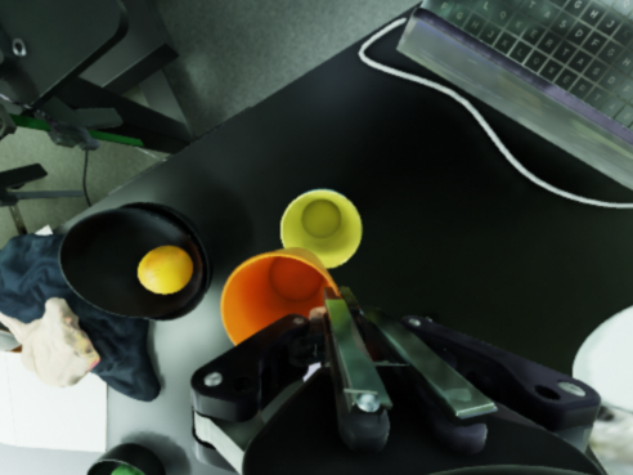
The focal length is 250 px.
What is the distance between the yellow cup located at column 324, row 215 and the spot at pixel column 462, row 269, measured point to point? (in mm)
206
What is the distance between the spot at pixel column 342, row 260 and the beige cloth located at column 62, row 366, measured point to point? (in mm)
423
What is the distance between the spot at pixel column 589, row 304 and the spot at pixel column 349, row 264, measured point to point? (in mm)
313
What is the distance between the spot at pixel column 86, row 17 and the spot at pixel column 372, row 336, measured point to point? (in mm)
432
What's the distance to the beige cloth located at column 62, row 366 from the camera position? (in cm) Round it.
29
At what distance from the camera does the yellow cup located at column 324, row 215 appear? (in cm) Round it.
31
